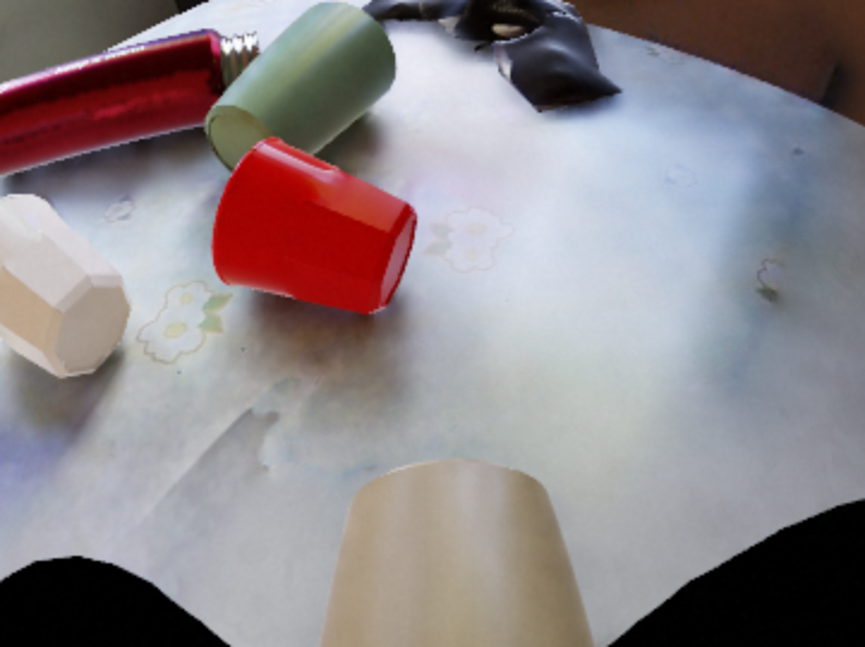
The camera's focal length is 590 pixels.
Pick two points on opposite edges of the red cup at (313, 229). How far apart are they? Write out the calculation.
True span ≈ 5.3 cm
Endpoints: (291, 296), (335, 166)
Span in pixels = √((335 − 291)² + (296 − 166)²) = 137 px
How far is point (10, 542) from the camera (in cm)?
16.9
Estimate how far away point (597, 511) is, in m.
0.18
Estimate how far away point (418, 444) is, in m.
0.20
